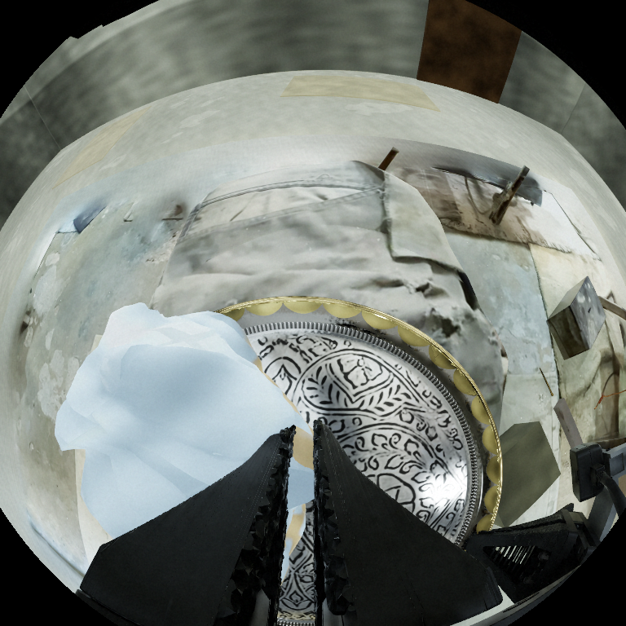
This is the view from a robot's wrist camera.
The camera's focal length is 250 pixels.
How far does the camera sit from the mauve-grey sharpening stone seen at 563,417? Answer in cm. A rough figure will do. Digits only.
38
How far does the camera sit from point 551,459? Answer in cm. A rough figure will do. Digits only.
29
How far does the camera sit from the mottled grey box seen at 575,308? Answer in cm. A rough figure will do. Digits only.
40
How far does the camera sit from point 332,352? Answer in cm. A rough figure will do. Digits only.
18
How far does the camera sit from point 312,165? Answer in cm. A rough figure will do. Digits only.
32
